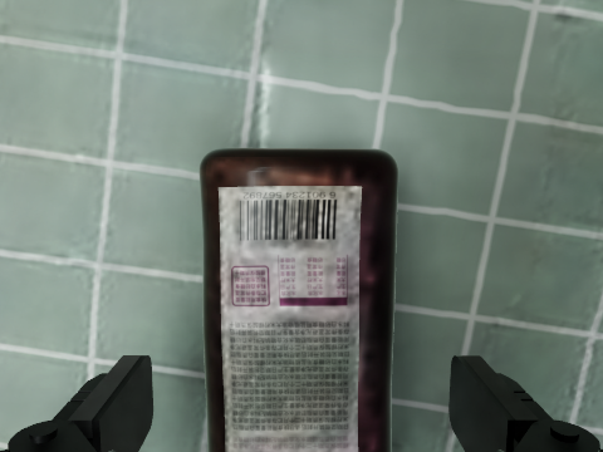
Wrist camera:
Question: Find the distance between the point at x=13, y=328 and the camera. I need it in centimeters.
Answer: 19.0 centimeters

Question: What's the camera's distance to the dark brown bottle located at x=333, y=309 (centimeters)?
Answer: 14.7 centimeters

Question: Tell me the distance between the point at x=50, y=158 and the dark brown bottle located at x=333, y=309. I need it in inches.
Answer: 4.7 inches

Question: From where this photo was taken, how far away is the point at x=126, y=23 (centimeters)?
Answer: 17.4 centimeters

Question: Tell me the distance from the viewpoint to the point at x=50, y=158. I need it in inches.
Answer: 7.1 inches

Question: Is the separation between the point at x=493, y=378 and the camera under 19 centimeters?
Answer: Yes

